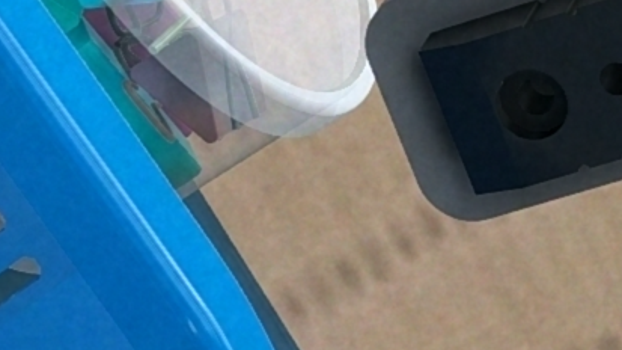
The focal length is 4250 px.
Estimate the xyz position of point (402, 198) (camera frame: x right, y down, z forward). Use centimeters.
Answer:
(3.0, 0.8, 137.1)

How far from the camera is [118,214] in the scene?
1.731 feet

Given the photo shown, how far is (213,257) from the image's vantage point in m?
0.54

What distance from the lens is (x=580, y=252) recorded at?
134.8 cm

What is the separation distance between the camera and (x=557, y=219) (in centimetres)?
135.1

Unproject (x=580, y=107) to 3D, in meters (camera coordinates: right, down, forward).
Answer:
(0.023, -0.006, 0.367)

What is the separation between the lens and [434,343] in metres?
1.37

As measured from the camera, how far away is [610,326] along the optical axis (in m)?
1.34

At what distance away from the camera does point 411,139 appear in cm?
38.0

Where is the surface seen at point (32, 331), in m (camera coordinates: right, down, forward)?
(-0.035, 0.020, 0.532)

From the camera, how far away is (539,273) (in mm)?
1354

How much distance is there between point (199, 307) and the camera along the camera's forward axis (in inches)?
20.90
